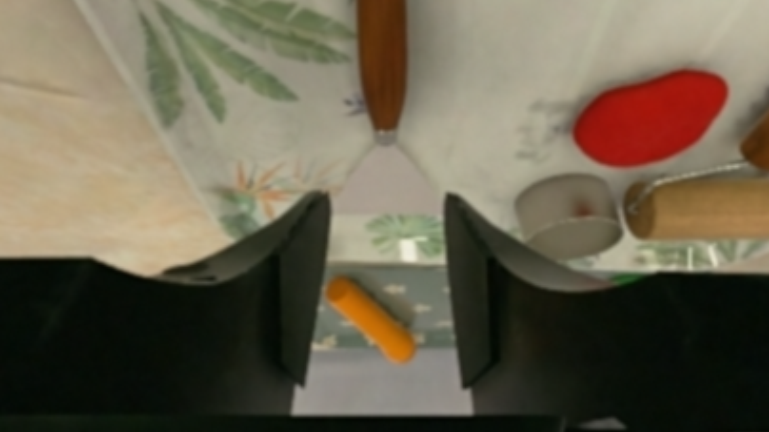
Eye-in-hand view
### If the hand keeps moving straight where it points, how far until the fingertips are level with the metal ring cutter?
4.6 cm.

### How far should I advance the hand so its fingertips are level with the red dough at column 653, row 107?
5.8 cm.

### How far ahead of the fingertips is the long orange stick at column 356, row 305, measured along the gripper's pointing direction?
5.4 cm.

